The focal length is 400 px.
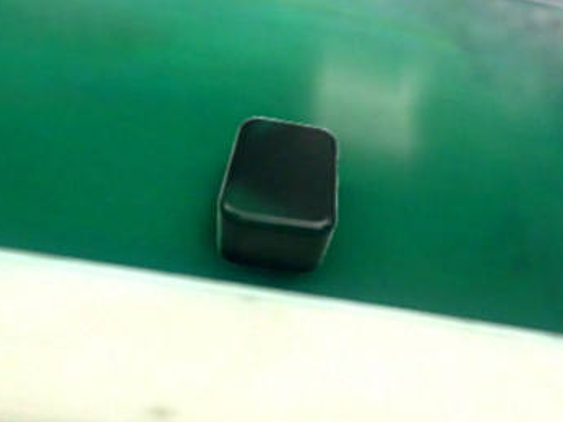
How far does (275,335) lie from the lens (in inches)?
5.56

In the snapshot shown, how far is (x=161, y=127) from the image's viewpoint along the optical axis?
19.5 centimetres

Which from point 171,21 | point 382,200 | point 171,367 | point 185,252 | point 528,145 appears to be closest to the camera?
point 171,367

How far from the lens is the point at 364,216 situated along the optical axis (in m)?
0.18

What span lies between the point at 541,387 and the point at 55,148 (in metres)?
0.21

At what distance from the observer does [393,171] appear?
0.646 feet

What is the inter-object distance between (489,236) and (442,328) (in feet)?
0.18

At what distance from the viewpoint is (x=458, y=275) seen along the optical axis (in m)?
0.16

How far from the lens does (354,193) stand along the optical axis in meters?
0.18

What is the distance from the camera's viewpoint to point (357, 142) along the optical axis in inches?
8.14

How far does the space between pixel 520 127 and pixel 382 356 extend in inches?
7.02

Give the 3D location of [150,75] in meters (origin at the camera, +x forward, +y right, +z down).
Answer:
(0.218, -0.069, -0.074)

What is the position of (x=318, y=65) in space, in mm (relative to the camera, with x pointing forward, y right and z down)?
(246, 25, -92)

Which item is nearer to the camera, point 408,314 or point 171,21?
point 408,314

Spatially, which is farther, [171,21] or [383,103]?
[171,21]

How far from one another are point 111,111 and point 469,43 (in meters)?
0.26

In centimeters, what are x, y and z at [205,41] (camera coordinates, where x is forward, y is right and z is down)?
(24.5, -4.6, -10.5)

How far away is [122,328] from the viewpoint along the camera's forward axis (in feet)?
0.45

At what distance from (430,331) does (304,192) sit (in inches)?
2.74

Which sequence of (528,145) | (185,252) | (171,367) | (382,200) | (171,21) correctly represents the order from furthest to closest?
(171,21) → (528,145) → (382,200) → (185,252) → (171,367)

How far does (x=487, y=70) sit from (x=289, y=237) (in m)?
0.23

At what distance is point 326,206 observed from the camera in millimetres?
140
